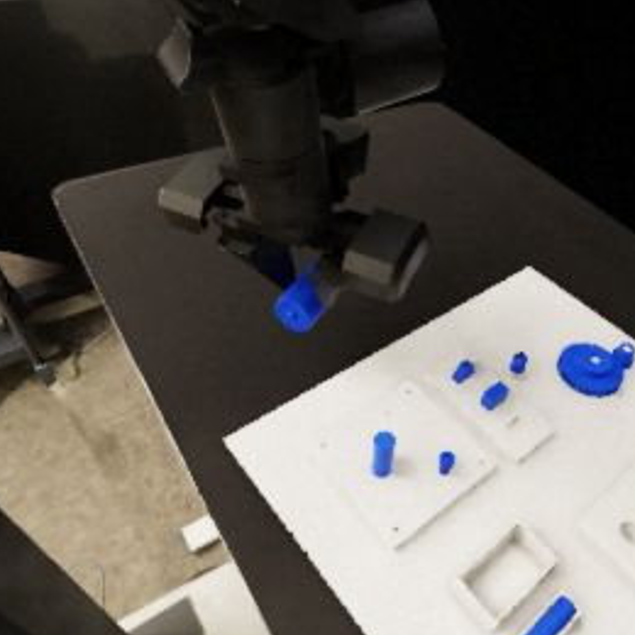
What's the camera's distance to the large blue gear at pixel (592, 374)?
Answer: Estimated at 18.3 inches.
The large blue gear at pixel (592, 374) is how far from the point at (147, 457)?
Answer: Approximately 47.9 inches.
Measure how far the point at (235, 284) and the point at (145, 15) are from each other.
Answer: ~45.5 inches
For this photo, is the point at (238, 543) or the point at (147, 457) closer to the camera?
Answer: The point at (238, 543) is closer to the camera.
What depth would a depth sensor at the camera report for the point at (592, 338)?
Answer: The camera is 20.4 inches from the point at (592, 338).
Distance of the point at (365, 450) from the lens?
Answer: 17.1 inches from the camera.
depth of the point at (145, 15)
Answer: 58.3 inches or so.
